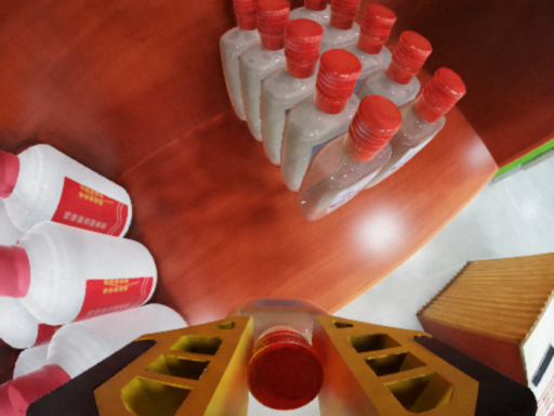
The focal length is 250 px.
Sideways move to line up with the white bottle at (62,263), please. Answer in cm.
13.8cm to the left.

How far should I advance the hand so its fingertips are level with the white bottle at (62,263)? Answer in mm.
33mm.

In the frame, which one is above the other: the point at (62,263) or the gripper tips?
The point at (62,263).

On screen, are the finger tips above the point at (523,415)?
Yes.

